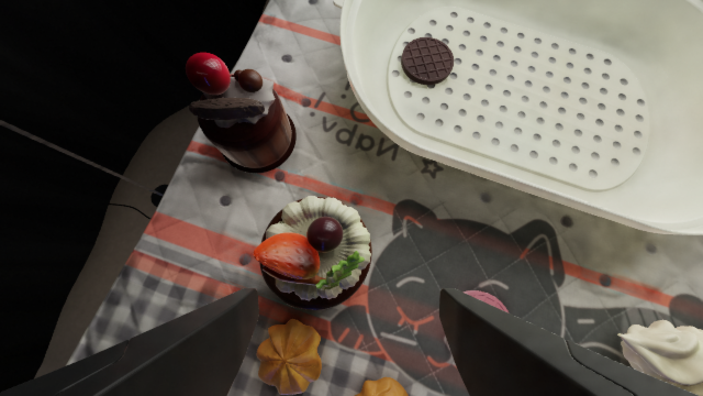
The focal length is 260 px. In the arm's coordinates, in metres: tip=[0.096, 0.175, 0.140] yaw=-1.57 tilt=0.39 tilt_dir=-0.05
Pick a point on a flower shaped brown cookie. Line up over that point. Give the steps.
Flower shaped brown cookie: at (289, 365)
Going straight down, the gripper lands at: (347, 287)
Error right in the image ≈ -0.035 m
Error up in the image ≈ -0.049 m
Image right, in the arm's axes = (cos(yaw), sin(yaw)) = (cos(-1.57), sin(-1.57)) = (0.001, -1.000)
Image up, in the arm's axes = (-sin(yaw), cos(yaw)) = (1.000, 0.001)
Move = error right × image right + error up × image up = -0.035 × (0.001, -1.000) + (-0.049) × (1.000, 0.001) = (-0.049, 0.035) m
Target = tip + move = (0.096, 0.175) + (-0.049, 0.035) = (0.047, 0.210) m
Length of the move = √((-0.049)² + 0.035²) = 0.060 m
Already lined up (within 0.02 m)? 0.060 ≥ 0.02, so no
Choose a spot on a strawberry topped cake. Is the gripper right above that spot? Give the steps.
Strawberry topped cake: at (305, 239)
Going straight down, the gripper lands at: (347, 287)
Error right in the image ≈ -0.021 m
Error up in the image ≈ 0.025 m
Image right, in the arm's axes = (cos(yaw), sin(yaw)) = (cos(-1.57), sin(-1.57)) = (0.001, -1.000)
Image up, in the arm's axes = (-sin(yaw), cos(yaw)) = (1.000, 0.001)
Move = error right × image right + error up × image up = -0.021 × (0.001, -1.000) + 0.025 × (1.000, 0.001) = (0.025, 0.021) m
Target = tip + move = (0.096, 0.175) + (0.025, 0.021) = (0.121, 0.196) m
Length of the move = √(0.025² + 0.021²) = 0.033 m
Lined up (within 0.02 m)? 0.033 ≥ 0.02, so no
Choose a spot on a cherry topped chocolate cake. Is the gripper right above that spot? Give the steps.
Cherry topped chocolate cake: at (258, 143)
Going straight down, the gripper lands at: (347, 287)
Error right in the image ≈ -0.058 m
Error up in the image ≈ 0.088 m
Image right, in the arm's axes = (cos(yaw), sin(yaw)) = (cos(-1.57), sin(-1.57)) = (0.001, -1.000)
Image up, in the arm's axes = (-sin(yaw), cos(yaw)) = (1.000, 0.001)
Move = error right × image right + error up × image up = -0.058 × (0.001, -1.000) + 0.088 × (1.000, 0.001) = (0.088, 0.058) m
Target = tip + move = (0.096, 0.175) + (0.088, 0.058) = (0.184, 0.233) m
Length of the move = √(0.088² + 0.058²) = 0.105 m
Lined up (within 0.02 m)? 0.105 ≥ 0.02, so no
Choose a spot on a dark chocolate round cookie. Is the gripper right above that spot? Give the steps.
Dark chocolate round cookie: at (433, 58)
Going straight down, the gripper lands at: (347, 287)
Error right in the image ≈ 0.073 m
Error up in the image ≈ 0.182 m
Image right, in the arm's axes = (cos(yaw), sin(yaw)) = (cos(-1.57), sin(-1.57)) = (0.001, -1.000)
Image up, in the arm's axes = (-sin(yaw), cos(yaw)) = (1.000, 0.001)
Move = error right × image right + error up × image up = 0.073 × (0.001, -1.000) + 0.182 × (1.000, 0.001) = (0.182, -0.073) m
Target = tip + move = (0.096, 0.175) + (0.182, -0.073) = (0.278, 0.102) m
Length of the move = √(0.182² + (-0.073)²) = 0.196 m
Lined up (within 0.02 m)? 0.196 ≥ 0.02, so no
